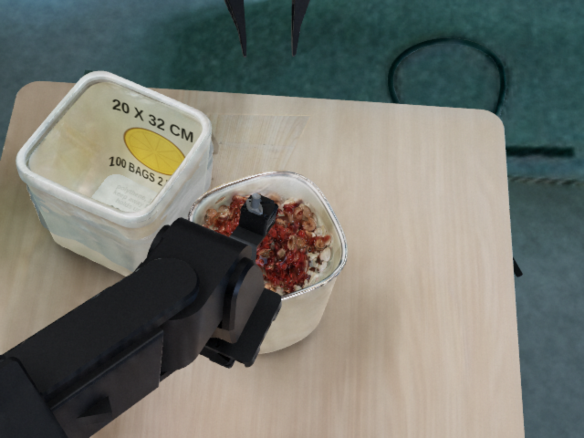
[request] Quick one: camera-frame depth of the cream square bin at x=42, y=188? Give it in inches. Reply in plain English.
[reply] From where the picture was taken, the cream square bin at x=42, y=188 is about 43.6 inches away.
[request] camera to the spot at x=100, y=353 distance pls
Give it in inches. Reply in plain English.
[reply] The distance between the lens and the spot at x=100, y=353 is 27.9 inches.
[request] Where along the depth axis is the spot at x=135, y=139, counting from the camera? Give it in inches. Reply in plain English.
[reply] From where the picture was taken, the spot at x=135, y=139 is about 48.6 inches away.
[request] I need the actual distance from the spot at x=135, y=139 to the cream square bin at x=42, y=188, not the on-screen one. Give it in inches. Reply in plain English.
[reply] A string stretched from the spot at x=135, y=139 to the cream square bin at x=42, y=188 would measure 6.3 inches.
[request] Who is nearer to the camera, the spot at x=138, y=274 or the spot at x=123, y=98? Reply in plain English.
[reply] Depth-wise, of the spot at x=138, y=274 and the spot at x=123, y=98, the nearer is the spot at x=138, y=274.
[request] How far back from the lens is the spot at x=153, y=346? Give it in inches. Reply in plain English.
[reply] From the lens, the spot at x=153, y=346 is about 29.1 inches away.
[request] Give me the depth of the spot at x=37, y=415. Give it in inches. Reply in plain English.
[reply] From where the picture was taken, the spot at x=37, y=415 is about 25.8 inches away.
